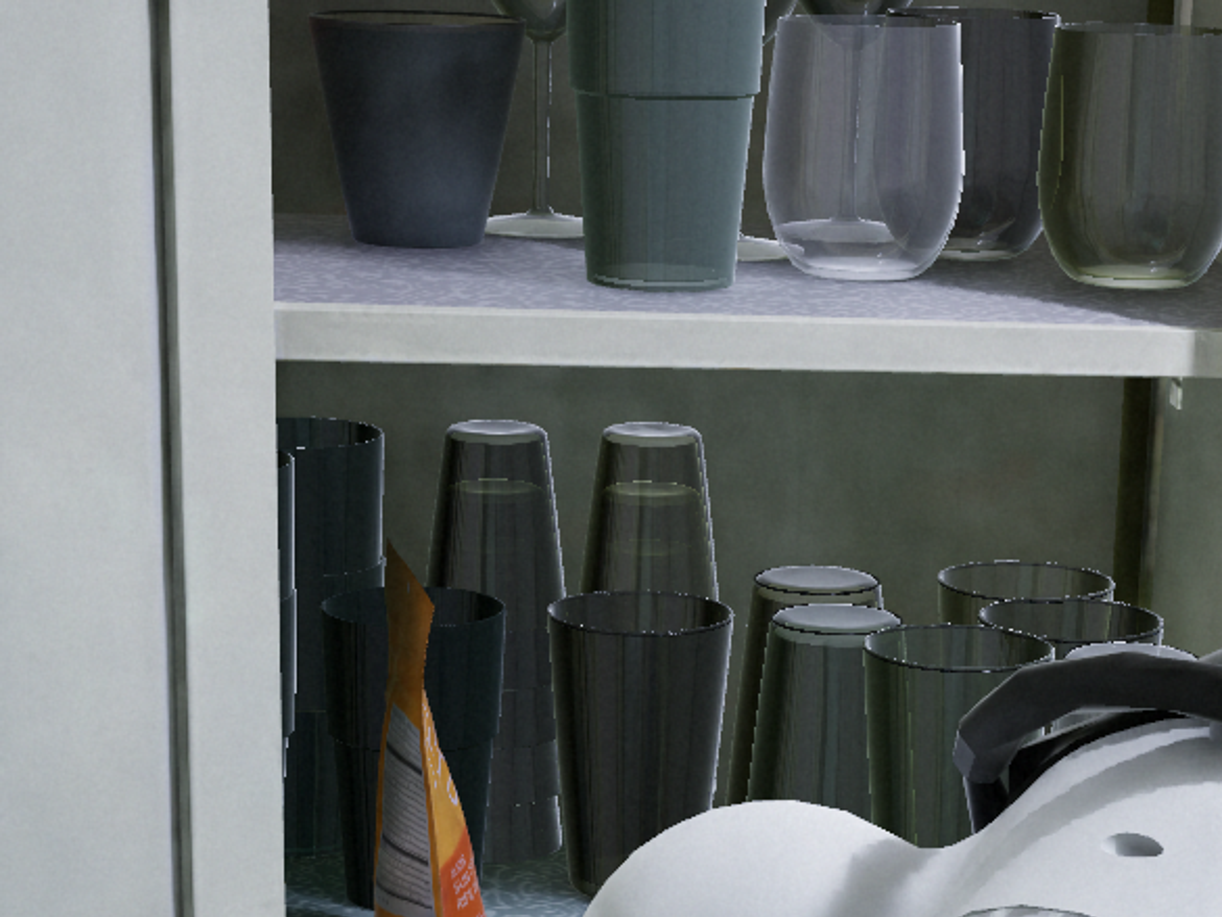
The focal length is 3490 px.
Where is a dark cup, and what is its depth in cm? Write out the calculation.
Location: (400, 101)
Endpoints: (330, 129), (507, 129)
Size in pixels = 507 − 330 = 177 px
Actual size ≈ 8.0 cm
Distance = focal length × actual size / size in pixels = 3490 × 8.0 / 177 = 157.7 cm
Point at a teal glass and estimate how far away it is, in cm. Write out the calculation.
Location: (642, 107)
Endpoints: (579, 146), (747, 146)
Size in pixels = 747 − 579 = 168 px
Actual size ≈ 7.1 cm
Distance = focal length × actual size / size in pixels = 3490 × 7.1 / 168 = 147.5 cm
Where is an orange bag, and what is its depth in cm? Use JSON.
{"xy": [425, 807], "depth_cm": 148.0}
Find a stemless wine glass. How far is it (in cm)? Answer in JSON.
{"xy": [1135, 128], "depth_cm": 148.5}
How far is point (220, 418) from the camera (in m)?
1.354
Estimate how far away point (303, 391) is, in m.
1.724
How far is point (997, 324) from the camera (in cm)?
143.2
